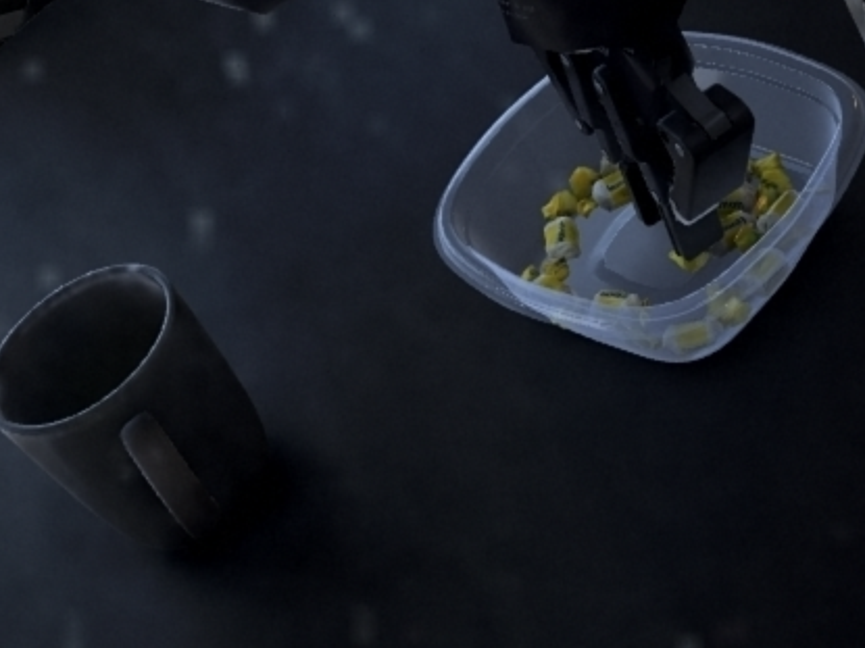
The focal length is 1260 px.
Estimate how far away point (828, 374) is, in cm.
50.7
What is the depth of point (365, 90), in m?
0.778
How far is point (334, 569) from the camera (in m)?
0.530
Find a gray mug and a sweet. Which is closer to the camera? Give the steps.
Gray mug: at (138, 380), depth ~ 49.3 cm
Sweet: at (557, 209), depth ~ 61.4 cm
Compare the depths: 49.3 < 61.4
Closer: gray mug
